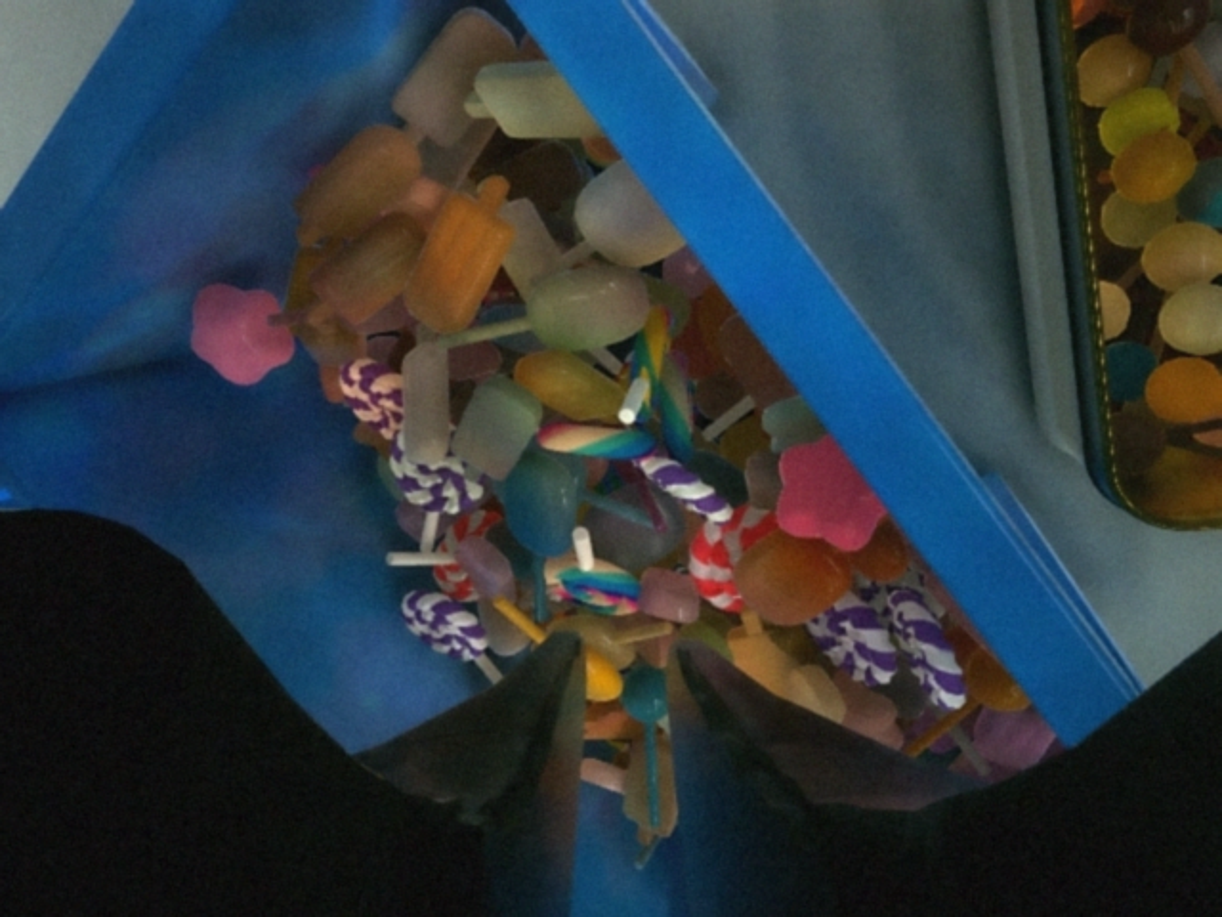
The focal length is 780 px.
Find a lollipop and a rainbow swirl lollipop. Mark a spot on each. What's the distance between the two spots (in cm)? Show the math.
Lollipop: at (571, 316), depth ≈ 14.8 cm
Rainbow swirl lollipop: at (613, 597), depth ≈ 17.5 cm
Offset across the image ≈ 5.9 cm
Depth offset = 17.5 − 14.8 = 2.7 cm
Total distance = √(offset across the image² + depth offset²) = √(5.9² + 2.7²) = 6.5 cm
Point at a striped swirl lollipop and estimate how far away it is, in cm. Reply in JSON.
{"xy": [459, 635], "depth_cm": 19.6}
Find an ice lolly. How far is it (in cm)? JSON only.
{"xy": [422, 365], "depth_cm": 16.9}
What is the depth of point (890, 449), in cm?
10.0
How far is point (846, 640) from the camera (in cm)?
16.1
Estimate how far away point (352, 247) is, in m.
0.161
